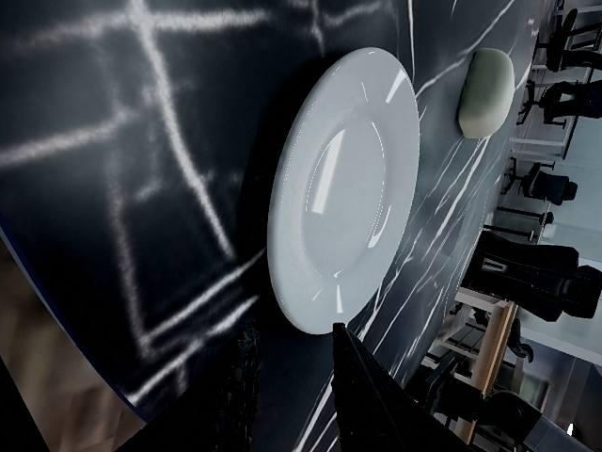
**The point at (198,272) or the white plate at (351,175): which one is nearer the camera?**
The point at (198,272)

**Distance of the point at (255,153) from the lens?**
13.1 centimetres

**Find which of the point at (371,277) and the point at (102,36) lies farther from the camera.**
The point at (371,277)

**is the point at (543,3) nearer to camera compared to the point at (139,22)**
No

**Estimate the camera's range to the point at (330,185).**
17.4 centimetres

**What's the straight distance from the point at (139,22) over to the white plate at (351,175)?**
12.7 centimetres

